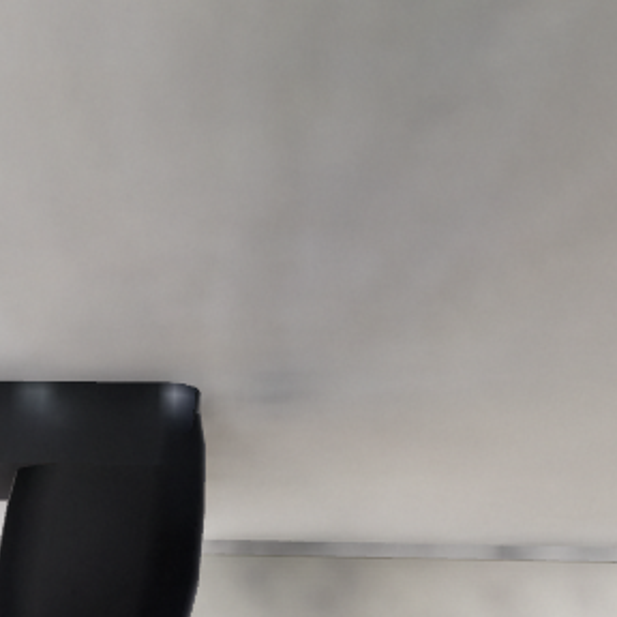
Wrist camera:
Now determine: the spot at pixel (363, 450) or the spot at pixel (243, 343), which is farther from the camera?
Answer:
spot at pixel (363, 450)
What's the camera's distance to the spot at pixel (390, 313), in centimetres? Number only.
Answer:
11.1
what is distance of the spot at pixel (215, 39) to the camera
Answer in centimetres. Number only.
Answer:
6.7
is the spot at pixel (579, 525) behind the spot at pixel (118, 110) depth-wise
Reply YES or NO.
Answer:
YES.
what depth is the spot at pixel (277, 435) at
Answer in centimetres. Number only.
Answer:
15.3
Distance from the spot at pixel (390, 313) to the spot at pixel (277, 435), in centimetres? Number only.
Answer:
4.7
